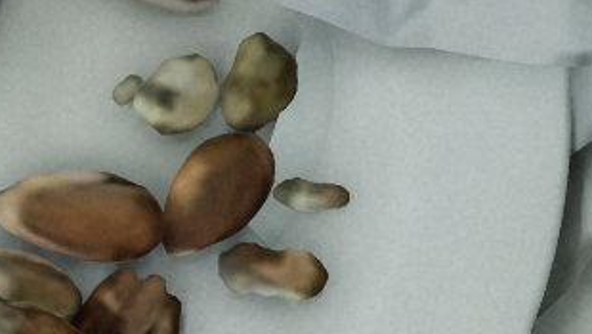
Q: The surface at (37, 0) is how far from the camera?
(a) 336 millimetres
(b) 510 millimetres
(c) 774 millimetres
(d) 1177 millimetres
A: (b) 510 millimetres
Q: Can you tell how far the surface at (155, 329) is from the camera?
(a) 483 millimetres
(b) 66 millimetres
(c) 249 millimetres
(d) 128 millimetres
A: (a) 483 millimetres
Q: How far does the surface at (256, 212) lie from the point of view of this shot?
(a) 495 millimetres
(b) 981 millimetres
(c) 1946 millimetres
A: (a) 495 millimetres
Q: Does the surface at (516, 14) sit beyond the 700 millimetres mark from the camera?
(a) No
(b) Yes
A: (a) No
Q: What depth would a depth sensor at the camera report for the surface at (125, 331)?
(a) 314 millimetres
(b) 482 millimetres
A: (b) 482 millimetres
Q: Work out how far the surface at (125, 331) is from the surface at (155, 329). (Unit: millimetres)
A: 5 millimetres.
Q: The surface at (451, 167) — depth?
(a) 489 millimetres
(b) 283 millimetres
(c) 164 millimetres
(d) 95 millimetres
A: (a) 489 millimetres
